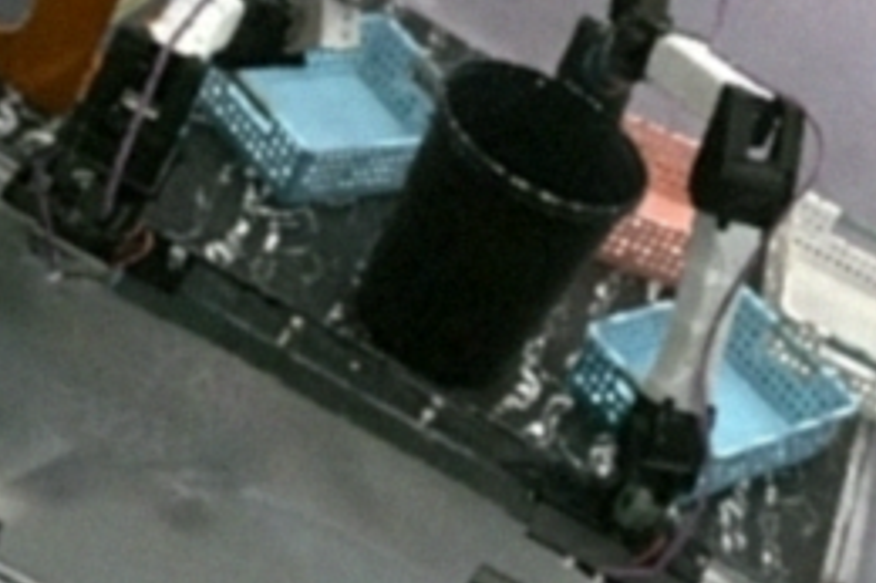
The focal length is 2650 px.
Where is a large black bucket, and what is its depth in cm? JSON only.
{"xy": [486, 200], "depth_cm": 261.3}
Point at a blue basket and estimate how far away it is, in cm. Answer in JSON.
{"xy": [759, 422], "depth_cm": 301.7}
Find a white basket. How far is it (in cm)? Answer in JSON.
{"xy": [874, 348], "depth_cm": 326.2}
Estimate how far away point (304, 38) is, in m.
2.671
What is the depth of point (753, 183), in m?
2.606
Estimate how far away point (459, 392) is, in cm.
278.0
